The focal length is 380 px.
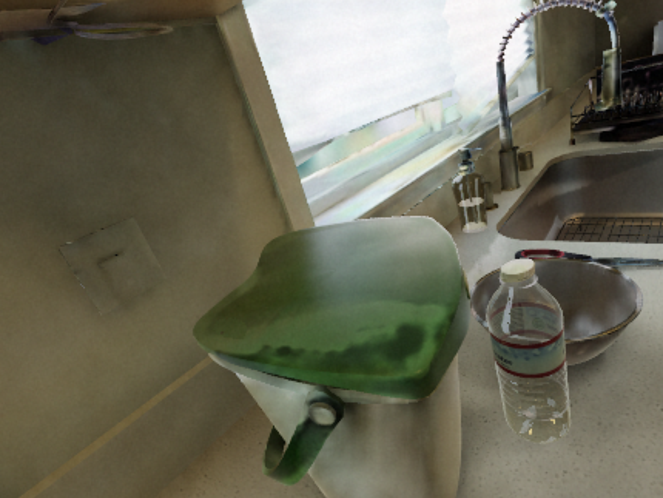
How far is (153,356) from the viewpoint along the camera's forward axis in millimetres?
476

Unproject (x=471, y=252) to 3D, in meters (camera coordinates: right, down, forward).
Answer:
(0.304, 0.010, 0.800)

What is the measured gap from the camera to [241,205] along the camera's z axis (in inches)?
21.99

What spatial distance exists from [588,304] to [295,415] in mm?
448

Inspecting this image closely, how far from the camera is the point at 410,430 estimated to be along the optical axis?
251 mm

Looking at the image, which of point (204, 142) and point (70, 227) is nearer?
point (70, 227)

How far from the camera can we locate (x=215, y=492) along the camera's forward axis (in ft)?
1.443

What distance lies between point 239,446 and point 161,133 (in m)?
0.406

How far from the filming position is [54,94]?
40.5 cm

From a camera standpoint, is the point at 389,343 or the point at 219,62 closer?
the point at 389,343

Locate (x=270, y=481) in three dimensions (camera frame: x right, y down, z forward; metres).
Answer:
(-0.069, 0.271, 0.429)

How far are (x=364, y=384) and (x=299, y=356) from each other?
47 millimetres

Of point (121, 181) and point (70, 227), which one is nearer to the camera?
point (70, 227)

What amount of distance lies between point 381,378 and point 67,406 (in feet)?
1.240

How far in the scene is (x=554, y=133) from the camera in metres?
1.533

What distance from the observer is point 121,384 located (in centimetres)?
45.1

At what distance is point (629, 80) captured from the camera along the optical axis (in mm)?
1406
